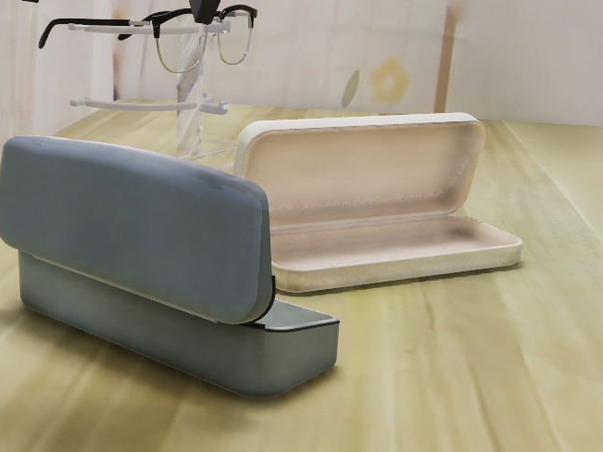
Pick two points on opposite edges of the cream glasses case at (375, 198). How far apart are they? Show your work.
Physical size ~ 9.8 cm
Edges: (365, 116), (386, 281)
Size in pixels = sqrt((386 - 365)**2 + (281 - 116)**2) = 166 px
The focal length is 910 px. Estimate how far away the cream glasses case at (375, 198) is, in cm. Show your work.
Depth = focal length * physical size / size in pixels = 910 * 9.8 / 166 = 53.7 cm
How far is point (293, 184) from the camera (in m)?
0.54
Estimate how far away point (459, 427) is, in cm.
34.5
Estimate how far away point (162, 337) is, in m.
0.38
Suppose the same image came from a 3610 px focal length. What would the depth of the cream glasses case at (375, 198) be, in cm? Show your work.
Depth = focal length * physical size / size in pixels = 3610 * 9.8 / 166 = 213.1 cm
